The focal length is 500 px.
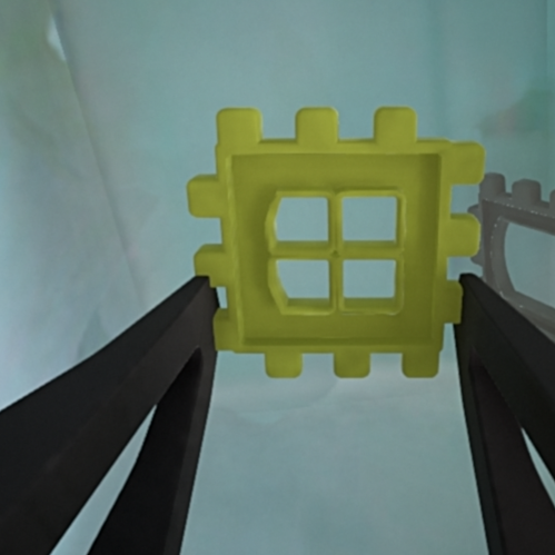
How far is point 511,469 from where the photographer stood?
8.4cm

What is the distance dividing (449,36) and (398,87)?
22 mm

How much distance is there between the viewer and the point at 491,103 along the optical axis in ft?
0.500

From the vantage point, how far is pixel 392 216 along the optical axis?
0.175m

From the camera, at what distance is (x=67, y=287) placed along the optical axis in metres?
0.167

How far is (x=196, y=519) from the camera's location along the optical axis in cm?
18.3

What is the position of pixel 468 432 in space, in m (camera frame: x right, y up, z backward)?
(0.037, -0.028, -0.095)

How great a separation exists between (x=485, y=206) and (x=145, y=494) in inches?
5.06

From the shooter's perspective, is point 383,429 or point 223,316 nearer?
point 223,316

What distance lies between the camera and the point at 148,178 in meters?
0.182

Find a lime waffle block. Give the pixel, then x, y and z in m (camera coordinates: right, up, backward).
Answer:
(389, 157), at (0.022, 0.023, -0.090)

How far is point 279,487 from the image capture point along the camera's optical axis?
18.7 cm

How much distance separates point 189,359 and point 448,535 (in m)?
0.107

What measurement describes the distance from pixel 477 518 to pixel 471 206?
0.323ft

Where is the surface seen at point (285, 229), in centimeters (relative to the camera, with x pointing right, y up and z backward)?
(0.5, 1.9, -18.3)

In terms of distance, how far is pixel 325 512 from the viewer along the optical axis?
6.84 inches
